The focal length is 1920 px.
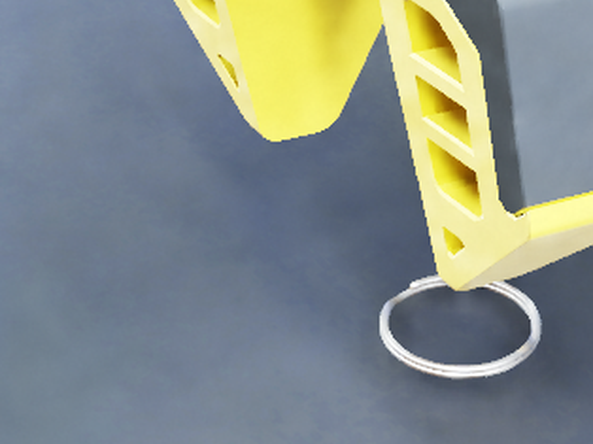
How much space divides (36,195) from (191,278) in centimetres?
4.0

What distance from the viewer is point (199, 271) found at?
356mm

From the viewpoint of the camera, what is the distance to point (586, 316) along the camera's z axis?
0.344 metres

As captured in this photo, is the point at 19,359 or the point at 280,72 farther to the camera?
the point at 19,359

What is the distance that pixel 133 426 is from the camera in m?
0.324

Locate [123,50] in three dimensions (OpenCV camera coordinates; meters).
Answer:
(-0.037, -0.037, 0.414)

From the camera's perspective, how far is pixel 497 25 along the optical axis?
0.224m

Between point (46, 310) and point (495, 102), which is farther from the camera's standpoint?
point (46, 310)

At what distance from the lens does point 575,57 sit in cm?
23.3

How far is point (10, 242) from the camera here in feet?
1.190

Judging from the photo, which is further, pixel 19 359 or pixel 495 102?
pixel 19 359

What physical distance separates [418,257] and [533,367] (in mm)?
35

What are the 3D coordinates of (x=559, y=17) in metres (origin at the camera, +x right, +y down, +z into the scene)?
(0.031, -0.024, 0.227)

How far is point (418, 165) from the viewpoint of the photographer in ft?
0.865

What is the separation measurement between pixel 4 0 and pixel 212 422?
0.472 feet

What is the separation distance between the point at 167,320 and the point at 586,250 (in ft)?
0.260

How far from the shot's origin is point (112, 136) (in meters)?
0.389
